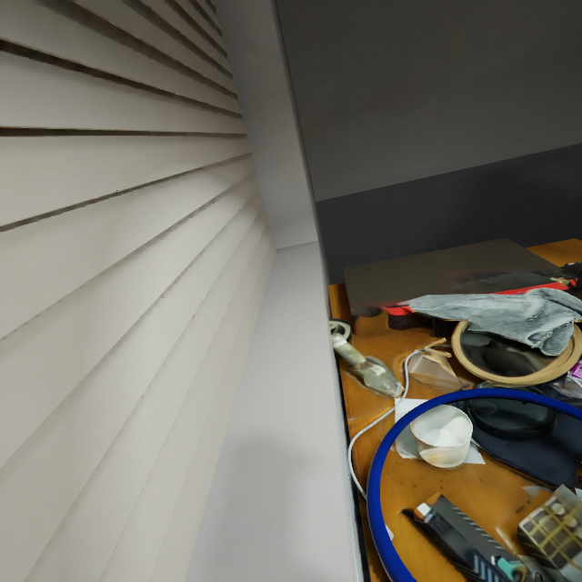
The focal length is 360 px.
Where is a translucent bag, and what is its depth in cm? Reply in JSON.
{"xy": [416, 368], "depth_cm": 56.1}
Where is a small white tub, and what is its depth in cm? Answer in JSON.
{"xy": [434, 428], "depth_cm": 44.6}
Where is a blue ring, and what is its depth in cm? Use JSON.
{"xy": [385, 555], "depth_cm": 31.2}
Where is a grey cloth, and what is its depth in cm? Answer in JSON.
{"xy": [536, 318], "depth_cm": 50.2}
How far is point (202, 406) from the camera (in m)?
0.34
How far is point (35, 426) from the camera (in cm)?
15.8
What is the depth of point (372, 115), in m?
1.74
